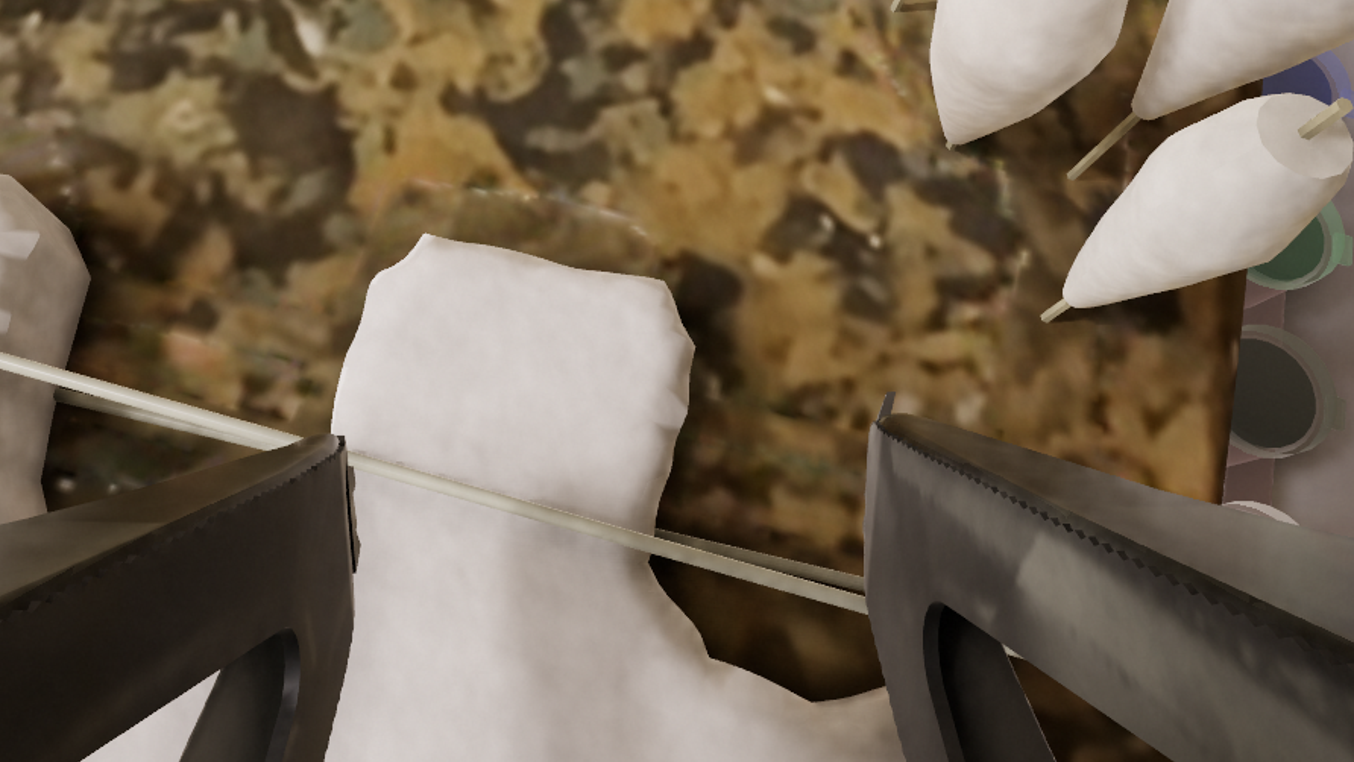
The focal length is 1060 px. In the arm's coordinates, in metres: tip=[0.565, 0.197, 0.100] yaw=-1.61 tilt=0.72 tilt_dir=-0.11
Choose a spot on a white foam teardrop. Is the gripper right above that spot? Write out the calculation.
White foam teardrop: at (1271, 167)
Where the gripper would land: (601, 523)
Gap right in the image ≈ 0.060 m
Gap up in the image ≈ 0.029 m
Image right, in the arm's axes = (cos(yaw), sin(yaw)) = (cos(-1.61), sin(-1.61)) = (-0.039, -0.999)
Image up, in the arm's axes = (-sin(yaw), cos(yaw)) = (0.999, -0.039)
Move = gap right × image right + gap up × image up = 0.060 × (-0.039, -0.999) + 0.029 × (0.999, -0.039) = (0.027, -0.061) m
Target = tip + move = (0.565, 0.197) + (0.027, -0.061) = (0.592, 0.136) m
Distance to move = √(0.027² + (-0.061)²) = 0.067 m
Lined up (within 0.02 m)? 0.067 ≥ 0.02, so no
